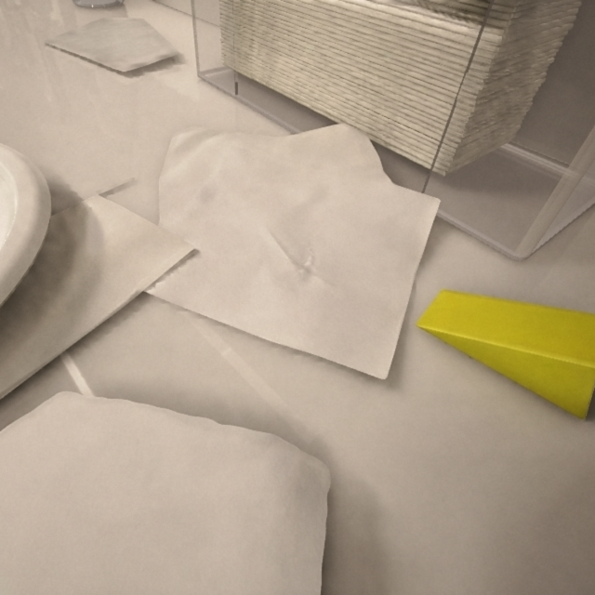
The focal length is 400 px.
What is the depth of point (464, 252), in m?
0.21
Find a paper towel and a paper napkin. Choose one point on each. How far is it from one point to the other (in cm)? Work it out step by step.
Paper towel: at (323, 203), depth ≈ 22.1 cm
Paper napkin: at (124, 53), depth ≈ 38.5 cm
Difference in the image plane ≈ 24.7 cm
Depth difference = 38.5 − 22.1 = 16.4 cm
Distance = √(difference in the image plane² + depth difference²) = √(24.7² + 16.4²) = 29.6 cm
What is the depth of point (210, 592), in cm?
8.9
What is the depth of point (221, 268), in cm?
19.0
